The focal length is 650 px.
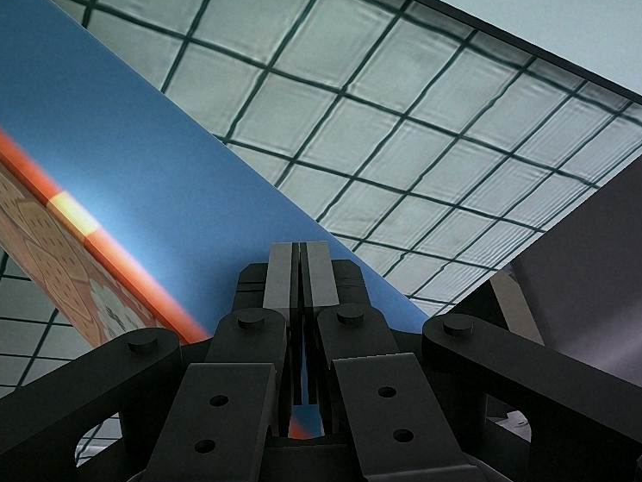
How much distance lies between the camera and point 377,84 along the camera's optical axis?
0.30 meters

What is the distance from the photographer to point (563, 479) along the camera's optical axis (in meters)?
0.09

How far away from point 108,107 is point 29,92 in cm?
2.5

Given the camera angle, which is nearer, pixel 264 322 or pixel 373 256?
pixel 264 322

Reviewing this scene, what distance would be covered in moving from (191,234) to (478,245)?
11.57 inches

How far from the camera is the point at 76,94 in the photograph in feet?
0.66

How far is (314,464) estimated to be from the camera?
8.2 cm

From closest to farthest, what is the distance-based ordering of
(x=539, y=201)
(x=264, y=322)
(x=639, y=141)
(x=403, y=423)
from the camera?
1. (x=403, y=423)
2. (x=264, y=322)
3. (x=639, y=141)
4. (x=539, y=201)

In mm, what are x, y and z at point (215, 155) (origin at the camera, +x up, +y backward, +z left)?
(25, -192, 32)

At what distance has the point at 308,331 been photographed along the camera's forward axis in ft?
0.41

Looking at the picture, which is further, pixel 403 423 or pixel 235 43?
pixel 235 43

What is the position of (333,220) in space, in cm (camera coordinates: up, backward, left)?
(1.2, -38.1, -0.8)

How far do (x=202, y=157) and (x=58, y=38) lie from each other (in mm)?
72

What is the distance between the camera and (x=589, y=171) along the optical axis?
15.23 inches

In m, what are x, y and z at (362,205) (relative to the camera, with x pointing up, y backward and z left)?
(0.021, -0.375, -0.024)

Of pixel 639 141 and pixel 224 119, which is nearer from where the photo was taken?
pixel 224 119

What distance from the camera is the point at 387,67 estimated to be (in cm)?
29.7

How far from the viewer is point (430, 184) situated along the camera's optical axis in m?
0.37

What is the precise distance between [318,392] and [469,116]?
0.800 ft

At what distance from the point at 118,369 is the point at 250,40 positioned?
7.85 inches

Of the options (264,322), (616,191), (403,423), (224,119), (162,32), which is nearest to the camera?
(403,423)

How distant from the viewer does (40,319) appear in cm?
41.1

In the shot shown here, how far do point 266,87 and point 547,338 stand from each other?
449mm
